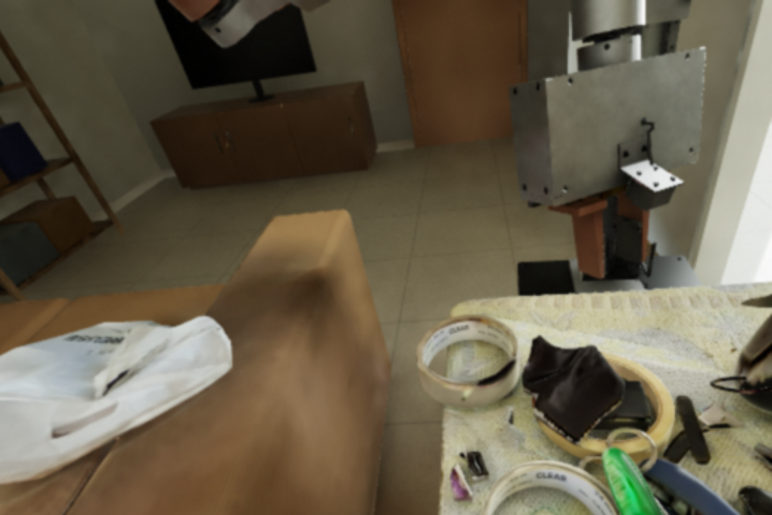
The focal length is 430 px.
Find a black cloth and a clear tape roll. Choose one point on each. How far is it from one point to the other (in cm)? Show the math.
Black cloth: pixel (575, 393), depth ≈ 33.7 cm
Clear tape roll: pixel (475, 398), depth ≈ 36.8 cm
Offset across the image ≈ 7.6 cm
Depth offset = 36.8 − 33.7 = 3.1 cm
Distance = √(offset across the image² + depth offset²) = √(7.6² + 3.1²) = 8.2 cm
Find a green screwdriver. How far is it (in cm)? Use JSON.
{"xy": [631, 483], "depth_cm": 26.5}
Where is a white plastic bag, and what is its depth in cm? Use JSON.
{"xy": [50, 428], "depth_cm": 53.1}
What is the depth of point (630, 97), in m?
0.30
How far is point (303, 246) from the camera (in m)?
1.00
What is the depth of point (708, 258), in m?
1.50
